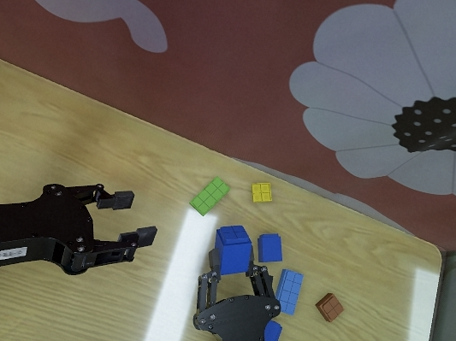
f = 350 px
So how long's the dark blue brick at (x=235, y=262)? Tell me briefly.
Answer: Roughly 5.2 cm at its longest.
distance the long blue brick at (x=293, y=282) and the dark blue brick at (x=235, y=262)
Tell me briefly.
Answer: Straight line: 20.3 cm.
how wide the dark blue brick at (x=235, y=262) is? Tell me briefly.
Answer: The dark blue brick at (x=235, y=262): about 3.4 cm.
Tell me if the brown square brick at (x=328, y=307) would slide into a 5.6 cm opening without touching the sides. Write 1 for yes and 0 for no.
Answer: 1
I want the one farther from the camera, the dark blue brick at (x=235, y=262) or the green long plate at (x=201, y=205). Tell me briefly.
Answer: That's the green long plate.
